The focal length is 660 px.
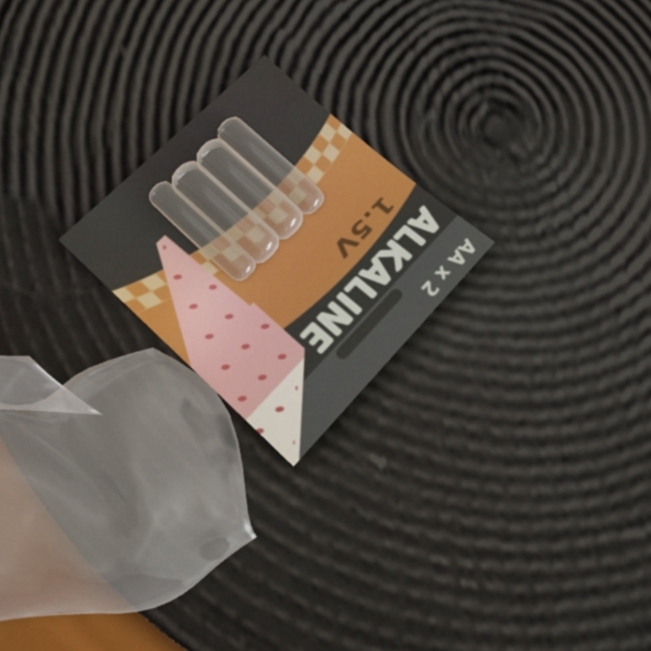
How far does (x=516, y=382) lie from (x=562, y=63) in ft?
0.402

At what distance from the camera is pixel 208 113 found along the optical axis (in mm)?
230

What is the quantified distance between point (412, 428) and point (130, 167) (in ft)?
0.427

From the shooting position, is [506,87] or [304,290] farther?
[506,87]

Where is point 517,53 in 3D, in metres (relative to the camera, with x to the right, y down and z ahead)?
(0.072, -0.103, 0.242)

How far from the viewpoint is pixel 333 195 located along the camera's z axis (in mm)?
227

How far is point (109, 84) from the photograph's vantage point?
234 millimetres

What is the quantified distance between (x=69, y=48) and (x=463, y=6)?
148mm

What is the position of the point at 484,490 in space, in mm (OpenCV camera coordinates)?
(50, 52, 211)

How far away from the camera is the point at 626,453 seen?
0.214 meters

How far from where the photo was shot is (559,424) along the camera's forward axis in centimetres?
21.5

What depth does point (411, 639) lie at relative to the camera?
0.662 ft

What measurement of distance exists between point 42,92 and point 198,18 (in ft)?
0.204

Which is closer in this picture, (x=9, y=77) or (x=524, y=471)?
(x=524, y=471)

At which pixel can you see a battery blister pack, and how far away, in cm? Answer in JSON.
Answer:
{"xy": [341, 267], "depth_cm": 22.0}

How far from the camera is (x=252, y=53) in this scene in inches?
9.38

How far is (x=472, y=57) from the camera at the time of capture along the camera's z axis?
0.790 feet
